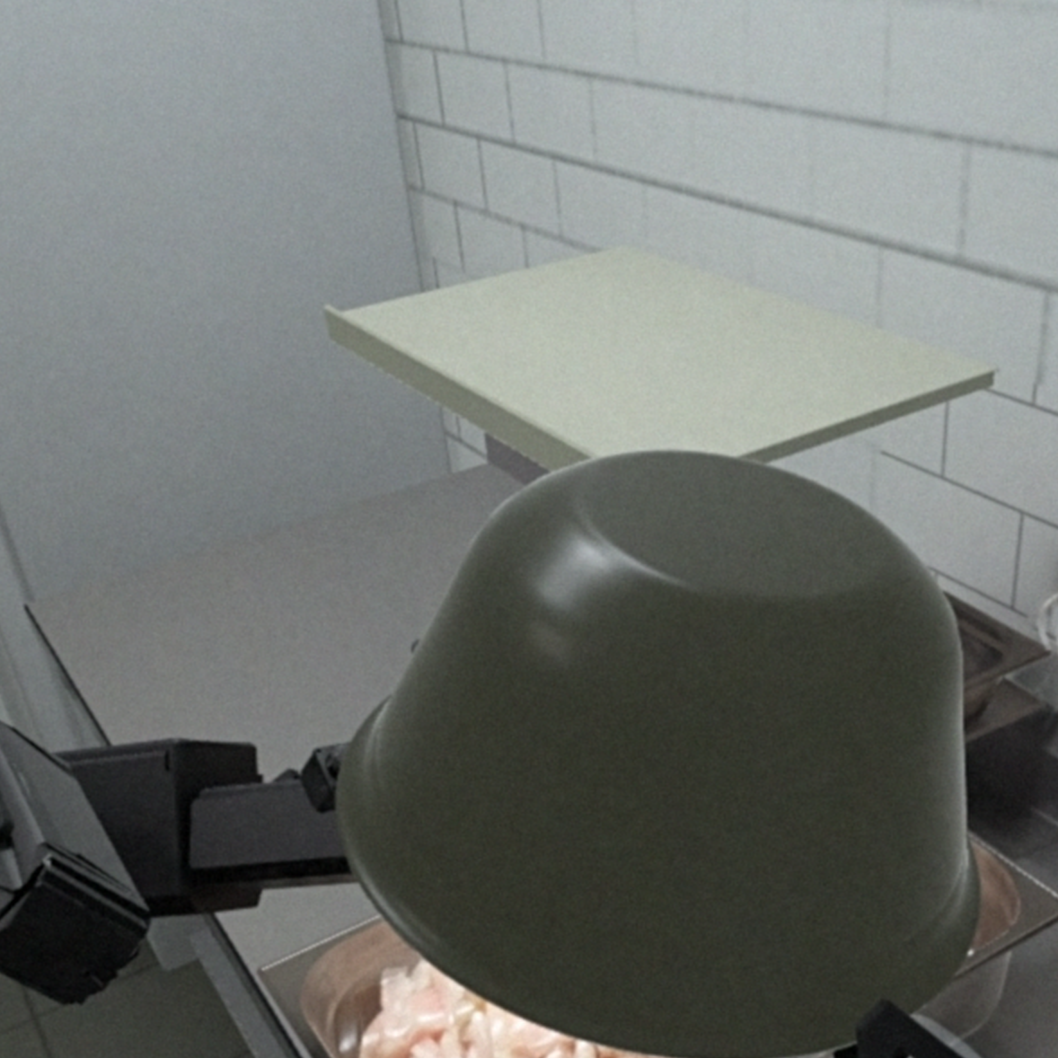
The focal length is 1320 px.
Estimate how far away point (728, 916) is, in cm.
42.7
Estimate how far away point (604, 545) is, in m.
0.44
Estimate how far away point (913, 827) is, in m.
0.45
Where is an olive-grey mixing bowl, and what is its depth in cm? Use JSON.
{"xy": [674, 758], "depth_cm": 41.3}
